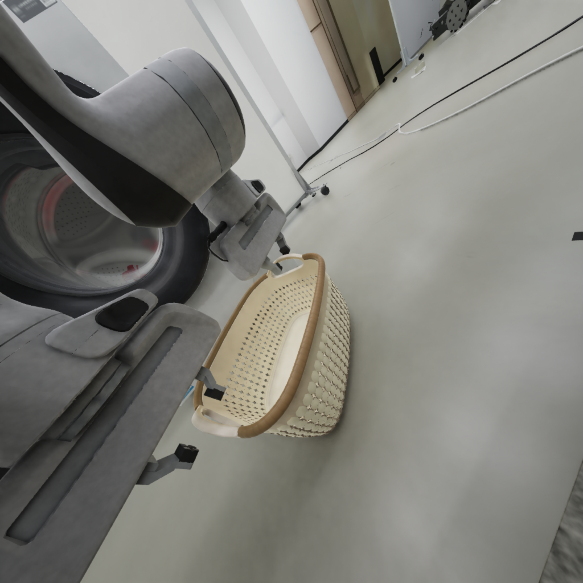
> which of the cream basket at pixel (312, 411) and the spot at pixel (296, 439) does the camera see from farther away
The spot at pixel (296, 439).
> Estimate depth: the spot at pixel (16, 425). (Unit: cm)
9.6 centimeters.
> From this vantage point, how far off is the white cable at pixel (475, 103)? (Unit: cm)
57.3 centimeters.
